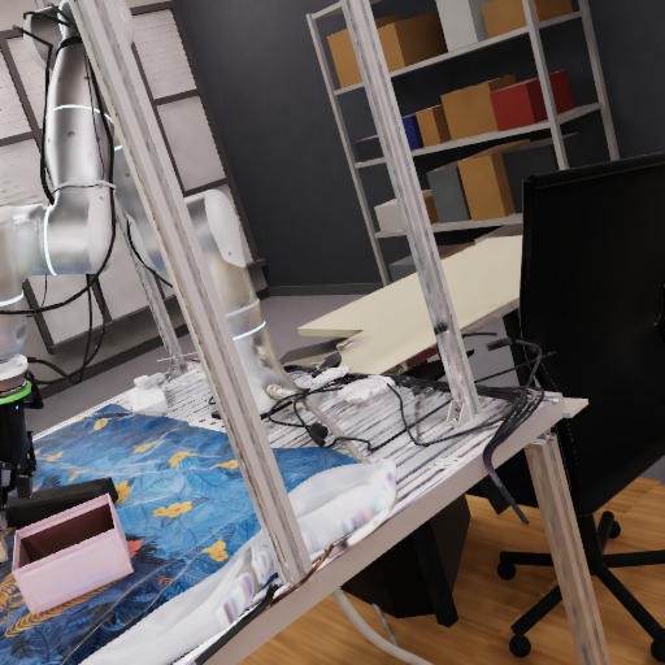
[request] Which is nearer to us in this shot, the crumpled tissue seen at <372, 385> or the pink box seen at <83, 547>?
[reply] the pink box
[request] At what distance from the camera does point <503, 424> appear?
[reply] 125 cm
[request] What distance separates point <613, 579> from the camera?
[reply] 187 cm
